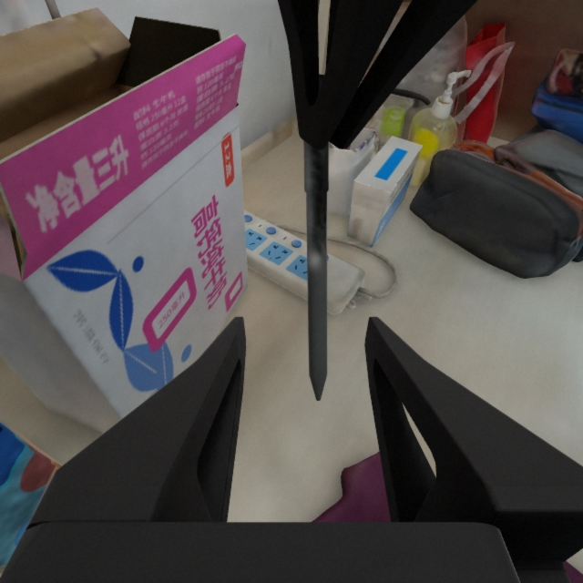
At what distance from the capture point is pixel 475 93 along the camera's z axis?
0.643m

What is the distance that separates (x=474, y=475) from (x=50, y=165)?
18.5 centimetres

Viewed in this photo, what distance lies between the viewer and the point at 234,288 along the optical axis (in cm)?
43.4

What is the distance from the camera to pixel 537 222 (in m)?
0.471

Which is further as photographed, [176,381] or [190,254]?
[190,254]

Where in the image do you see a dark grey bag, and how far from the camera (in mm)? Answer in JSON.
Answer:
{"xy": [455, 186], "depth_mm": 529}

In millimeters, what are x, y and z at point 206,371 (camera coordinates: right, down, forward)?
(-21, 20, 91)

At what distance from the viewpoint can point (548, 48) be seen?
26.42 inches

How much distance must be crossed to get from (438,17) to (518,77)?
2.628 feet

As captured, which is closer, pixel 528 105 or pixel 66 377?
pixel 66 377

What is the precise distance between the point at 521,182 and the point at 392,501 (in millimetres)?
501

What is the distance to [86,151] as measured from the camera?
0.173m

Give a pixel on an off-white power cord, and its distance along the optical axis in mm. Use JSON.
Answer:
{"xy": [379, 296], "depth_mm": 457}

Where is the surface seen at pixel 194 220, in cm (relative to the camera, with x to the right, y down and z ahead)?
(-7.9, -5.7, 29.9)

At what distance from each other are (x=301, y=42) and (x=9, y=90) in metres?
0.209

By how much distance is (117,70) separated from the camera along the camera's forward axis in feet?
1.030

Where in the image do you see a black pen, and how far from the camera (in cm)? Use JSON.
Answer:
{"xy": [314, 162], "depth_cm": 15.3}

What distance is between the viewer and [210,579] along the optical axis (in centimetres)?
4.9

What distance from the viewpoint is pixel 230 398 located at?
11.6cm

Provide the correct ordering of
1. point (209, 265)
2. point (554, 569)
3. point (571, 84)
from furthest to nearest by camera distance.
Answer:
point (571, 84) > point (209, 265) > point (554, 569)
